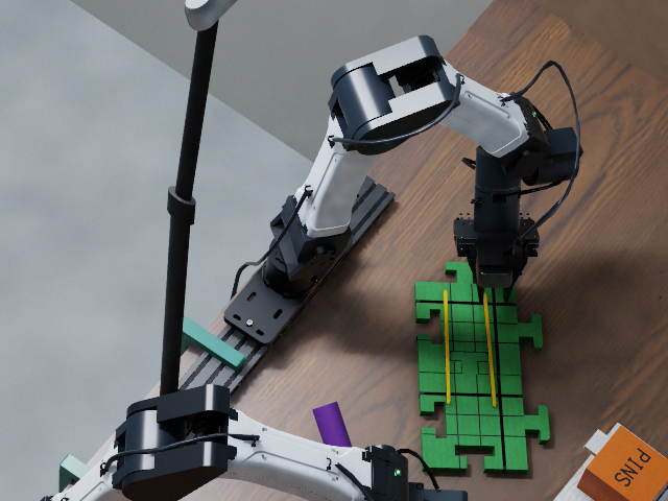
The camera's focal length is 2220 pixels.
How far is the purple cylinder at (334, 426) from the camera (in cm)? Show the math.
True size ≈ 3.1 cm
Endpoints: (319, 432), (344, 424)
Apparent size = √((344 − 319)² + (432 − 424)²) = 26 px
Depth = focal length × true size ÷ apparent size = 2220 × 3.1 ÷ 26 = 264.7 cm
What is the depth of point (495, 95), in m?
2.592
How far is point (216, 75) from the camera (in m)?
3.817
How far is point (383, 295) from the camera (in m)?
2.858
